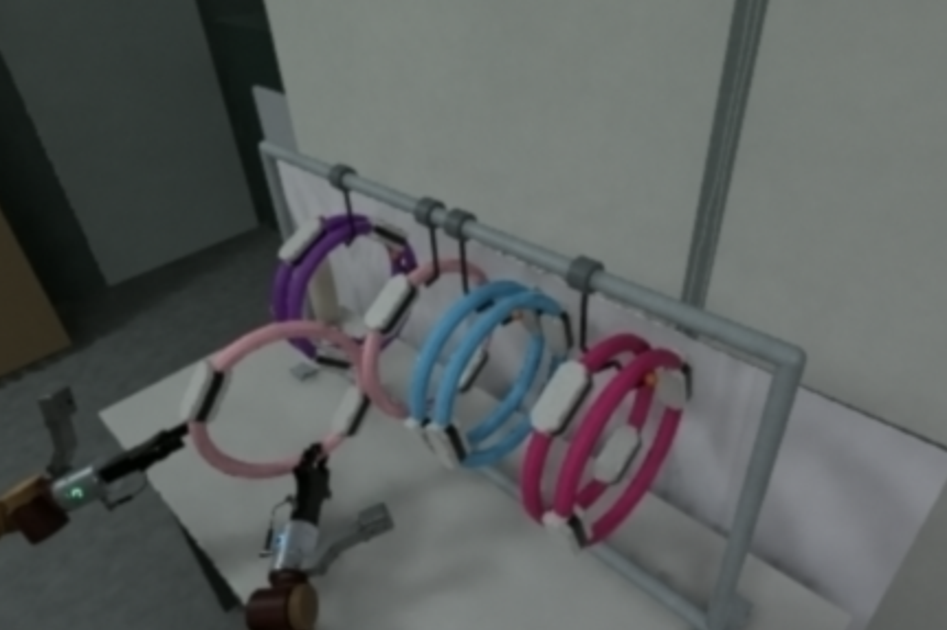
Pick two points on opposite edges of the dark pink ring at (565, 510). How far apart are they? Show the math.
Real size ~ 27.5 cm
Edge pixels: (566, 553), (668, 349)
Apparent size = sqrt((668 - 566)**2 + (553 - 349)**2) = 228 px
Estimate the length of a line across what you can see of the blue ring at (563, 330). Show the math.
Real size ~ 27.4 cm
Edge pixels: (453, 469), (541, 294)
Apparent size = sqrt((541 - 453)**2 + (469 - 294)**2) = 196 px
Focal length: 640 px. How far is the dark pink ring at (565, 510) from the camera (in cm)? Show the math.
Distance = focal length * real size / apparent size = 640 * 27.5 / 228 = 77.2 cm
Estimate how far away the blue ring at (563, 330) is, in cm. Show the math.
Distance = focal length * real size / apparent size = 640 * 27.4 / 196 = 89.5 cm
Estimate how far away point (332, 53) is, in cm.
165.5
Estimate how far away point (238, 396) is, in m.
1.362
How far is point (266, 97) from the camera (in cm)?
207.9
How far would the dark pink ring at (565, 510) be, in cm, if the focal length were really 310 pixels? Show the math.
Distance = focal length * real size / apparent size = 310 * 27.5 / 228 = 37.4 cm
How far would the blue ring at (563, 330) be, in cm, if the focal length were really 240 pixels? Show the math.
Distance = focal length * real size / apparent size = 240 * 27.4 / 196 = 33.6 cm
